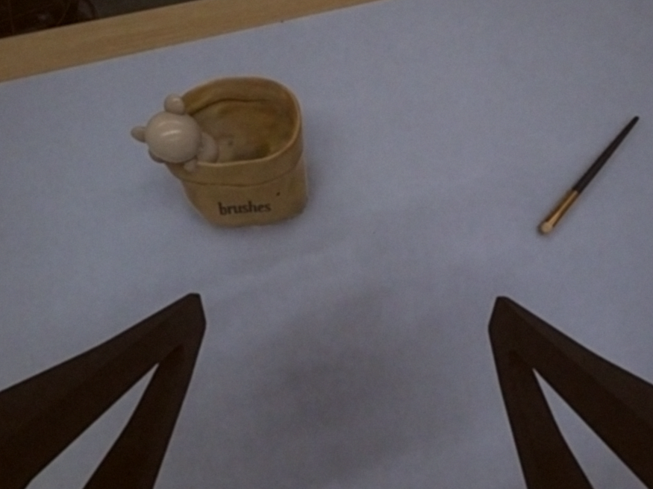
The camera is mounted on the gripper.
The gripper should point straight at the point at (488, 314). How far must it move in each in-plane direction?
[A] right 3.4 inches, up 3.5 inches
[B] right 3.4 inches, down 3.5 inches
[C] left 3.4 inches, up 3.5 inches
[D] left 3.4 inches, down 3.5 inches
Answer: B
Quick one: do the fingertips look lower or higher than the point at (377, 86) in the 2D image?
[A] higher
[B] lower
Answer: B
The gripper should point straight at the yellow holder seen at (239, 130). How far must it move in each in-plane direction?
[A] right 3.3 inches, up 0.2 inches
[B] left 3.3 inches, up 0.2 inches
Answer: B
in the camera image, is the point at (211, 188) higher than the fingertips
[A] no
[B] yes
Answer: B
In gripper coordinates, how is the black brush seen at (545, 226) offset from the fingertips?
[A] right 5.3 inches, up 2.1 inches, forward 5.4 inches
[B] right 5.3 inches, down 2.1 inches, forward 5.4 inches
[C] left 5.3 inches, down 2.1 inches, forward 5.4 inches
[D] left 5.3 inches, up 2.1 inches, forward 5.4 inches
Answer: B
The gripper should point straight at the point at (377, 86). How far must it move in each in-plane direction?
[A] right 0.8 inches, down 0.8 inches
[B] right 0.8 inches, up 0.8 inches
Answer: B
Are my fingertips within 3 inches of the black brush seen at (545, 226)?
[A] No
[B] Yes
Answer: A
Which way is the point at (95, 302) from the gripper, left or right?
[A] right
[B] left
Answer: B
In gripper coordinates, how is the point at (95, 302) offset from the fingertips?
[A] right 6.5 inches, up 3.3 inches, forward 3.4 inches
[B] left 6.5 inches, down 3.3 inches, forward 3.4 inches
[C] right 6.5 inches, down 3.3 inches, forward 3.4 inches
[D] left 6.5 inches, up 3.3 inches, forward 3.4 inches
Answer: B
